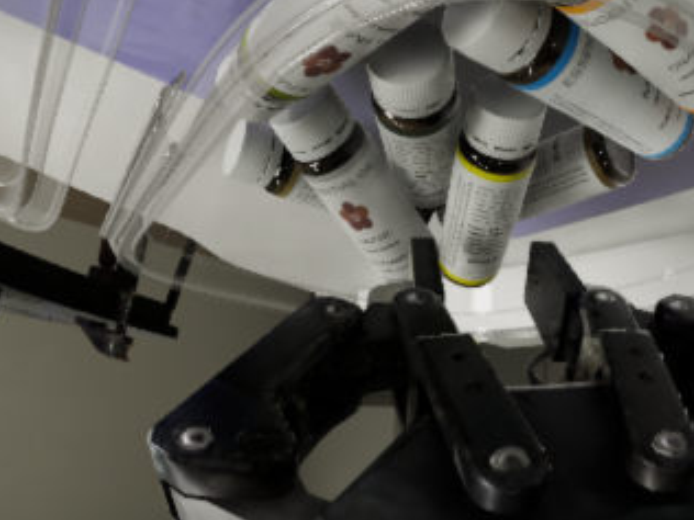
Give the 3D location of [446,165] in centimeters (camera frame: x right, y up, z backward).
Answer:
(2.9, 2.8, -15.8)

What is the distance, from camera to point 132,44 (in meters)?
0.151

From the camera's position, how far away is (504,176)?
0.477ft

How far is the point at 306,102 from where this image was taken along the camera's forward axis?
0.147 meters

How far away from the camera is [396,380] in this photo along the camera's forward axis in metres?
0.126

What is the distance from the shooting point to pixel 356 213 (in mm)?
166

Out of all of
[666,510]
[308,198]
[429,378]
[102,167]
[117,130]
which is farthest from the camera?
[102,167]

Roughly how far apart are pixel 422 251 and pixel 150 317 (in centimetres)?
51.2

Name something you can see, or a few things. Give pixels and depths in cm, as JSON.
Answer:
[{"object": "white cylindrical container", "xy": [473, 196], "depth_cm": 15.6}]

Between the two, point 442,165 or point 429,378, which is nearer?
point 429,378

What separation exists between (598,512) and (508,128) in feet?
0.317

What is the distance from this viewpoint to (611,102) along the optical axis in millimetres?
114

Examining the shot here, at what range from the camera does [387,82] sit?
119 mm

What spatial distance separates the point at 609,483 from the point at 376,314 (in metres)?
0.069

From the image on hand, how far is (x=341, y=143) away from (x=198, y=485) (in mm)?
101

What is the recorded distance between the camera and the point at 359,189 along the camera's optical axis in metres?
0.160

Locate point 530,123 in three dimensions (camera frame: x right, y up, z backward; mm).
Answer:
(47, 34, -132)

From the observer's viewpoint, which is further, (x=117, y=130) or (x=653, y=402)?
(x=117, y=130)
